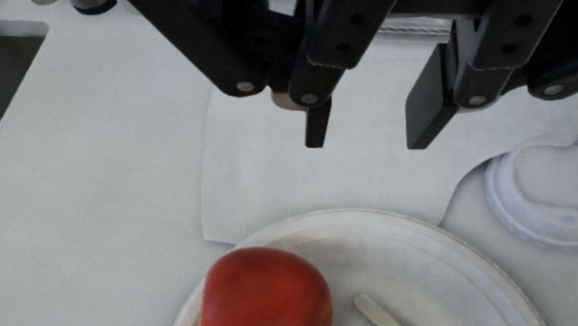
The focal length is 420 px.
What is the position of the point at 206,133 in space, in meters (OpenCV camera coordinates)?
(-0.067, -0.021, 0.345)

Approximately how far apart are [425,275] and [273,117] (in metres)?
0.171

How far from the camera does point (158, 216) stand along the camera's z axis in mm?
306

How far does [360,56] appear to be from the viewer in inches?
3.94

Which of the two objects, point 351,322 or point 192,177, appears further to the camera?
point 192,177

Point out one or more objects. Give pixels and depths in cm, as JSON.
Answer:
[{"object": "red apple", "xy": [265, 290], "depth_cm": 19.4}, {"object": "small cup lid", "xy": [549, 183], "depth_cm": 28.7}]

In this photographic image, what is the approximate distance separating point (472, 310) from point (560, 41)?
0.596 feet

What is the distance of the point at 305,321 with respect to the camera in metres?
0.194

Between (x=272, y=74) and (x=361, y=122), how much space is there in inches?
8.83

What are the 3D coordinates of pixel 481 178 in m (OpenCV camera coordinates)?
(0.141, 0.014, 0.309)

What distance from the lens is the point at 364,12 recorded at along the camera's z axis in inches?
3.43

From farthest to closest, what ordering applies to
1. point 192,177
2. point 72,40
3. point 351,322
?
point 72,40, point 192,177, point 351,322

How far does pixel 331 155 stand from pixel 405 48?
0.429 feet

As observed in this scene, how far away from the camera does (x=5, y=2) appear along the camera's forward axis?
0.461m

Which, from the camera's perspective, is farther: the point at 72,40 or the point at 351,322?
the point at 72,40

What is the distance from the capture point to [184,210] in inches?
12.11

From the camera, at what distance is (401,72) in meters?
0.369

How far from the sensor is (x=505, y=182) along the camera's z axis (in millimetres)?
288
